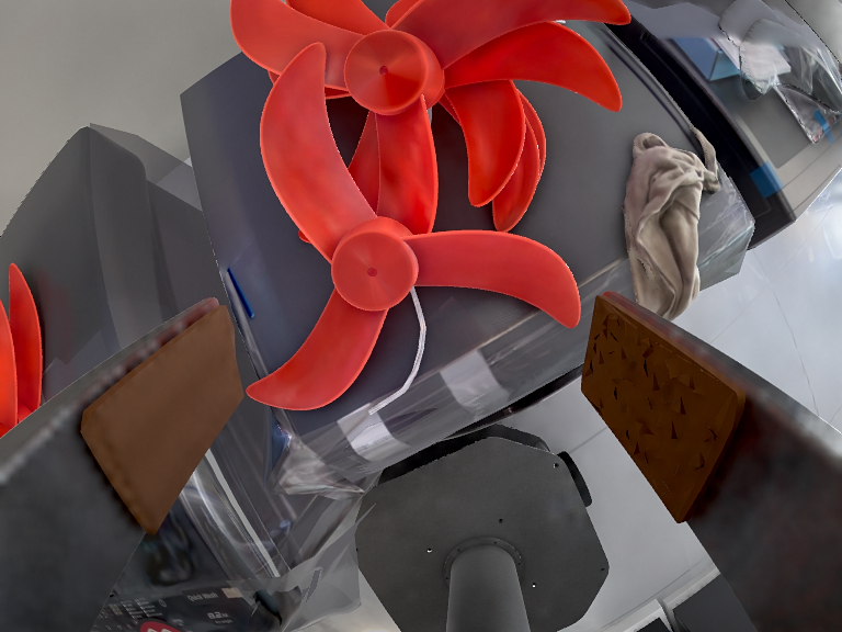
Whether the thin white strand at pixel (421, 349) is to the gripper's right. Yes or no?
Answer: Yes
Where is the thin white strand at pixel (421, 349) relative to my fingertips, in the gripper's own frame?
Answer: 10 mm to the right; 106 mm down; 236 mm forward
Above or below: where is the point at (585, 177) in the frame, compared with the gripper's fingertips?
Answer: Above
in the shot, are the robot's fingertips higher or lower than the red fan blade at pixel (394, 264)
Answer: Lower
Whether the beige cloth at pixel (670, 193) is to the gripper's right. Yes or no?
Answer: Yes
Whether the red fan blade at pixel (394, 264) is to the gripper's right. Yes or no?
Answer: No
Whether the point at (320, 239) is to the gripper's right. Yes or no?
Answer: No
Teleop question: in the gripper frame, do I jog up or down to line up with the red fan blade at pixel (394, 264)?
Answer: Down
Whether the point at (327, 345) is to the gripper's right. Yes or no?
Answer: No
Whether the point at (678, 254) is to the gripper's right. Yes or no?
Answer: Yes
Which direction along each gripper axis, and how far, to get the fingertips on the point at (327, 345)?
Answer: 74 mm to the left; 96 mm down; 224 mm forward
